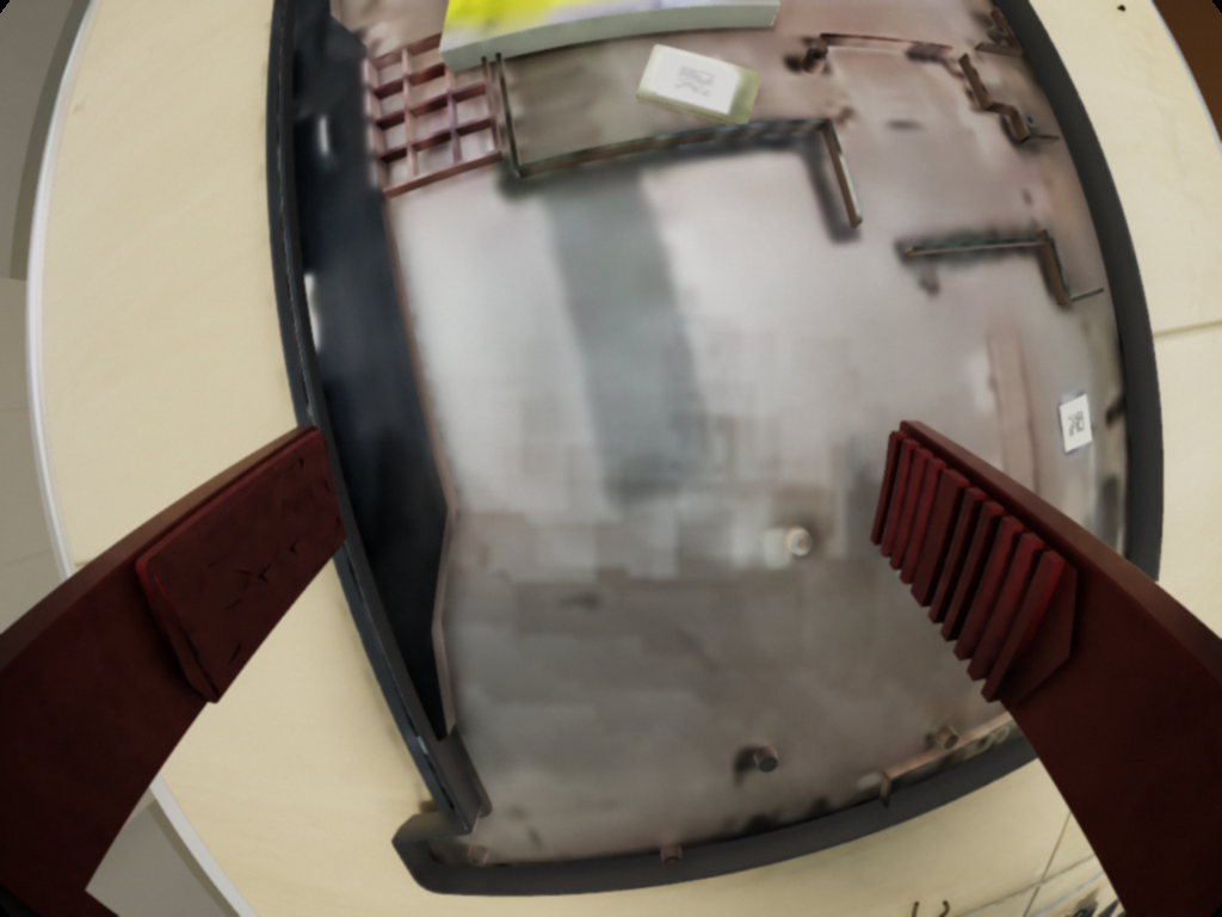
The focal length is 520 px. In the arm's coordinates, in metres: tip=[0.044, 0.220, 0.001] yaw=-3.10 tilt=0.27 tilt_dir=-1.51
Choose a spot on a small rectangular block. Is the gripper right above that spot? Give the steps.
Small rectangular block: pixel (724, 104)
Spot straight below the gripper: (609, 466)
Gap right in the picture ~ 0.026 m
Gap up in the picture ~ 0.080 m
Picture right, in the arm's axes = (cos(yaw), sin(yaw)) = (cos(-3.10), sin(-3.10)) = (-0.999, -0.042)
Picture up, in the arm's axes = (-sin(yaw), cos(yaw)) = (0.042, -0.999)
Move = gap right * picture right + gap up * picture up = 0.026 * (-0.999, -0.042) + 0.080 * (0.042, -0.999) = (-0.023, -0.081) m
New position = tip + move = (0.044, 0.220) + (-0.023, -0.081) = (0.021, 0.139) m
Distance to move = sqrt((-0.023)**2 + (-0.081)**2) = 0.084 m
Lined up (within 0.02 m)? 0.084 >= 0.02, so no
